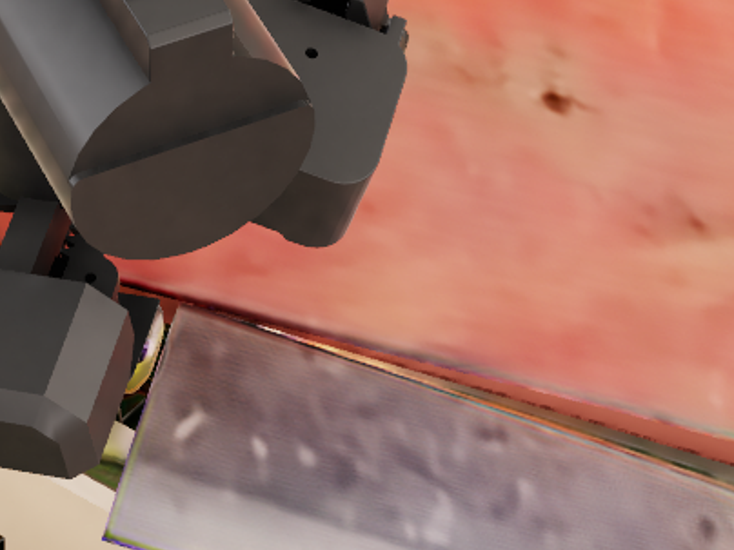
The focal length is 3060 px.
1. Who is nearer to the camera, the cleaver knife at (376, 440) or the spot at (335, 77)?
spot at (335, 77)
2. Who is nearer to the camera, the spot at (148, 247) or the spot at (347, 431)?
spot at (148, 247)
3. Who is nearer to the camera, the spot at (384, 491) or the spot at (235, 120)?
spot at (235, 120)
4. Who is nearer to the camera, the spot at (215, 104) or the spot at (102, 438)?
spot at (215, 104)
5. Estimate the distance that separates the cleaver knife at (376, 440) and the spot at (215, 104). Measure in inches. Leave out the unit.
9.3
